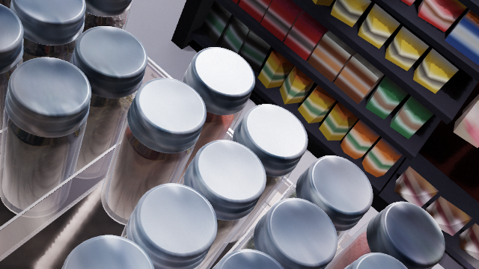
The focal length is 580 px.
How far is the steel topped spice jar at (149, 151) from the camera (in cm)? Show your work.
Actual size ≈ 4.2 cm
Edges: (118, 139), (184, 165)
Size in pixels = √((184 - 118)² + (165 - 139)²) = 71 px
Depth = focal length · actual size / size in pixels = 580 · 4.2 / 71 = 34.3 cm
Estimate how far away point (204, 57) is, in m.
0.36
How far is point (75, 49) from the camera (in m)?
0.33
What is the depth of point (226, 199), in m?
0.30
